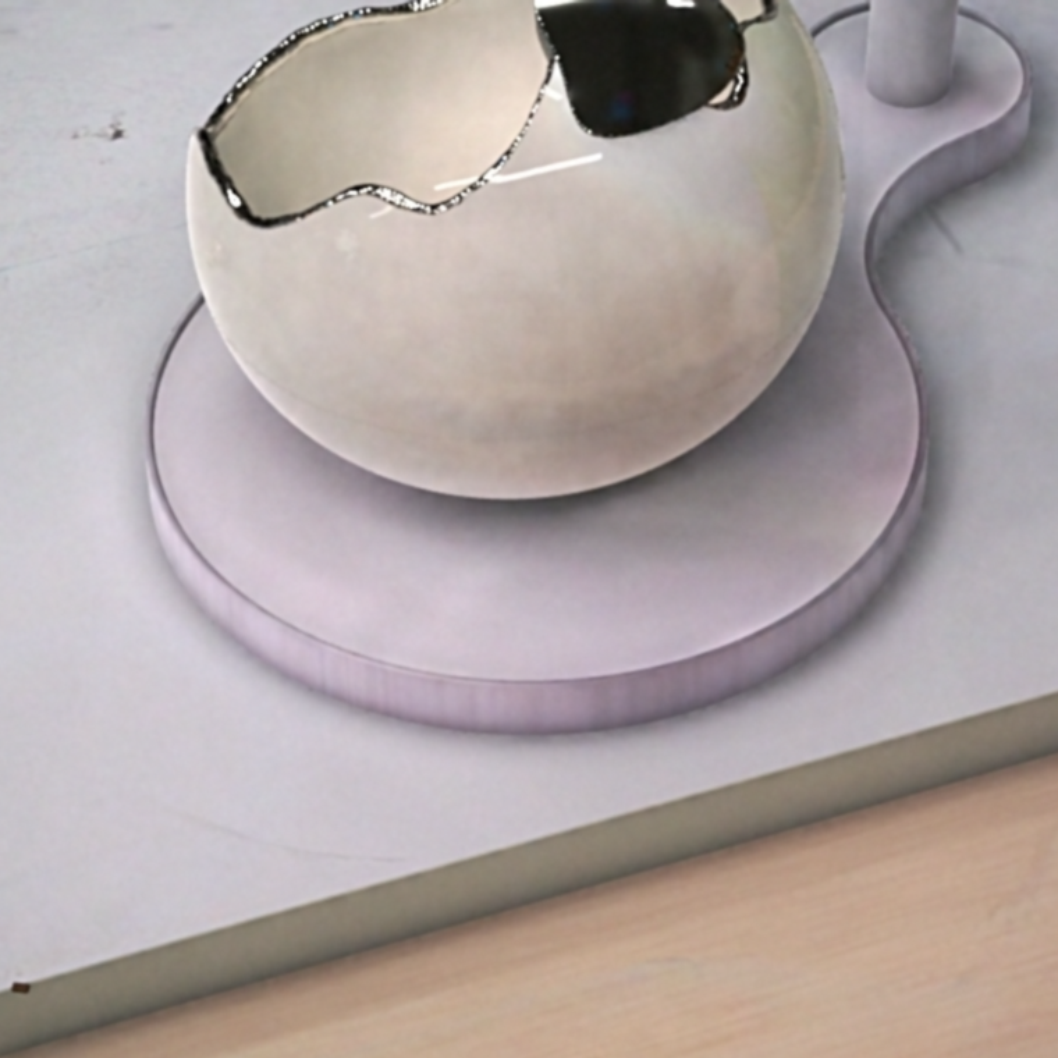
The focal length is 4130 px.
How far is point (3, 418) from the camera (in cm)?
90.7
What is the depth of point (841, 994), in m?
0.805
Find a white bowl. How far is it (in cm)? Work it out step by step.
Pixel: (455, 235)
Endpoints: (190, 249), (838, 249)
Span in the image = 838 - 190 = 648 px
Actual span ~ 13.0 cm
Distance from the camera = focal length * actual span / span in the image = 4130 * 13.0 / 648 = 82.9 cm
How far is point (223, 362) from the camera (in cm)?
89.7
